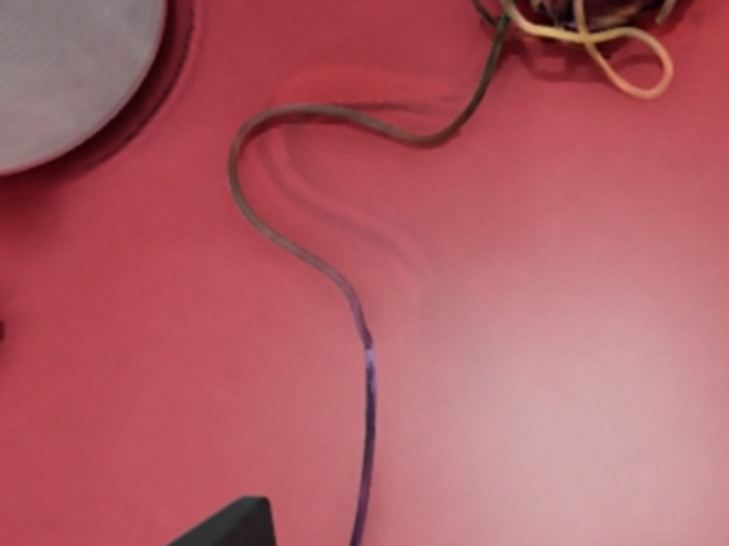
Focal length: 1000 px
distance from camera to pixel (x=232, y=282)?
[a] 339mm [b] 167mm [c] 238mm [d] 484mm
c
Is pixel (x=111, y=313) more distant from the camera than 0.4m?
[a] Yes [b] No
b
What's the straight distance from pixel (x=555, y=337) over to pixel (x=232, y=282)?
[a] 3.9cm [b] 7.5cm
b
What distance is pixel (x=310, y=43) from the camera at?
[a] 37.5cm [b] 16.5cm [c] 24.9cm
c
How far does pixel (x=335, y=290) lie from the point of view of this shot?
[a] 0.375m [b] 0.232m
b
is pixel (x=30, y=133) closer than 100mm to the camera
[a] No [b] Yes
a
